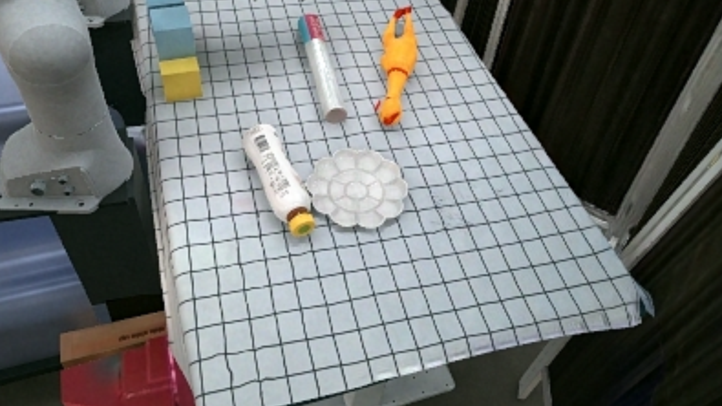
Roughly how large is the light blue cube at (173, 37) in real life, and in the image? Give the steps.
Physical size ≈ 9.6 cm
Edge pixels: (168, 7), (177, 58)
Size in the image = √((177 − 168)² + (58 − 7)²) = 52 px
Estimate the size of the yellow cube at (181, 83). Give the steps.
Physical size ≈ 8.1 cm
Edge pixels: (177, 58), (184, 100)
Size in the image = √((184 − 177)² + (100 − 58)²) = 43 px
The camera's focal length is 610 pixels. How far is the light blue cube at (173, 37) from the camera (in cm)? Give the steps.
Depth = focal length × physical size / size in the image = 610 × 9.6 / 52 = 112.6 cm
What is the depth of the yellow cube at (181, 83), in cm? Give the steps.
Depth = focal length × physical size / size in the image = 610 × 8.1 / 43 = 114.9 cm
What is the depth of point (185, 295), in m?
0.916
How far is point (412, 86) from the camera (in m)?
1.266
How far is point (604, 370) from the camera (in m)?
1.135
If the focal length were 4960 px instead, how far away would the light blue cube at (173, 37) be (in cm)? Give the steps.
Depth = focal length × physical size / size in the image = 4960 × 9.6 / 52 = 915.7 cm
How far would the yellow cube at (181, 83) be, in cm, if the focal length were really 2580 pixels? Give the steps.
Depth = focal length × physical size / size in the image = 2580 × 8.1 / 43 = 486.0 cm
